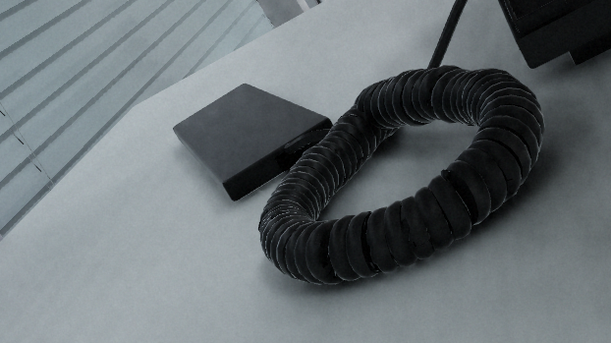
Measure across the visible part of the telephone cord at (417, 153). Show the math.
Actual size ≈ 7.7 cm
Opposite edges: (282, 273), (509, 73)
Apparent size = √((509 - 282)² + (273 - 73)²) = 303 px
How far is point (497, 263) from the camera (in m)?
0.23
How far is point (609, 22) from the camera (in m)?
0.30
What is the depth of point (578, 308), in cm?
19.1
